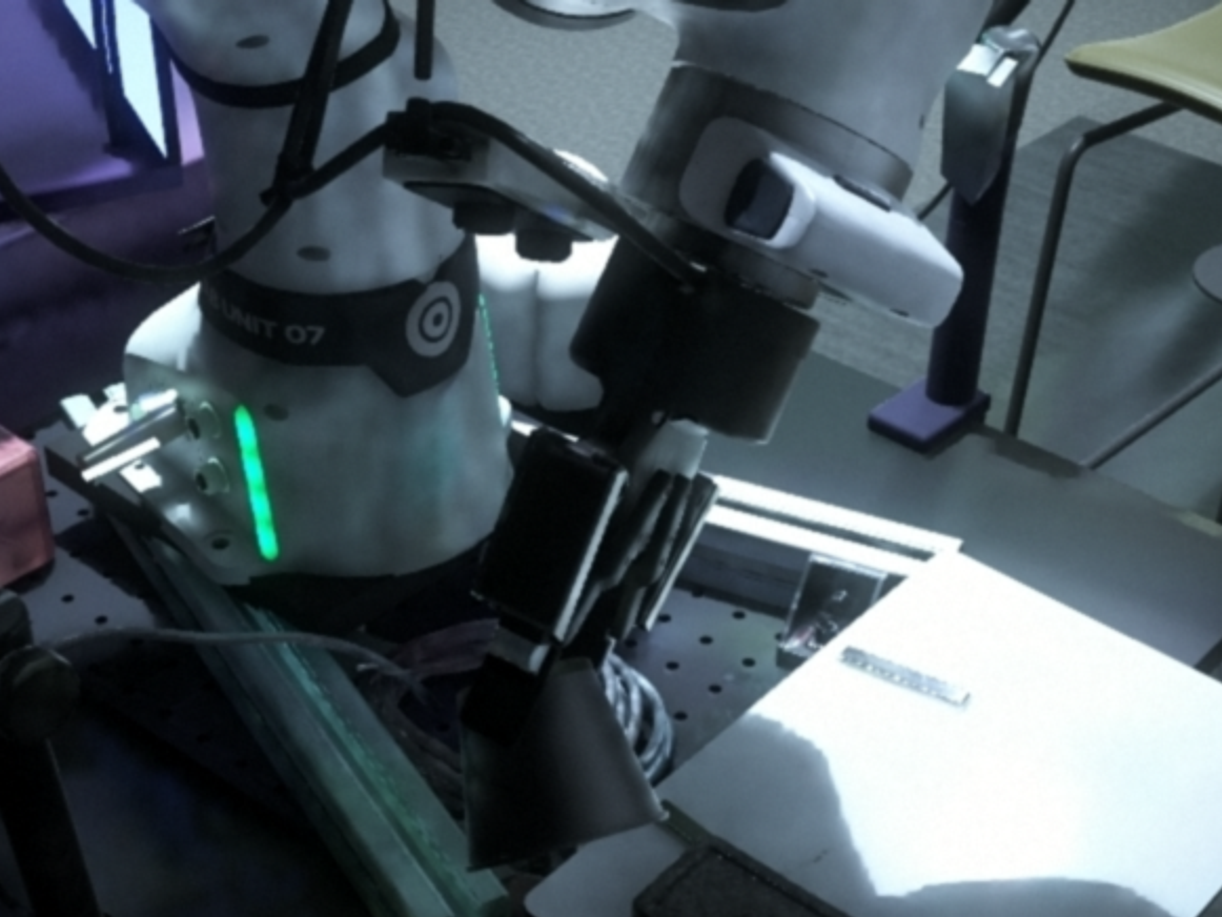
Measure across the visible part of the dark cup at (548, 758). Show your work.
Real span: about 5.8 cm
Edges: (462, 784), (626, 736)
Apparent span = sqrt((626 - 462)^2 + (784 - 736)^2) = 171 px
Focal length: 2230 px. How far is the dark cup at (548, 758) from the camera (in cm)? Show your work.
Distance from the camera = focal length * real span / apparent span = 2230 * 5.8 / 171 = 75.6 cm
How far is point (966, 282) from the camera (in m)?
1.167
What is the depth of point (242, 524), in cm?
103.0
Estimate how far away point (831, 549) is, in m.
1.044
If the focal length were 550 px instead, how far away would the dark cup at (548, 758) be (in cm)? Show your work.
Distance from the camera = focal length * real span / apparent span = 550 * 5.8 / 171 = 18.7 cm
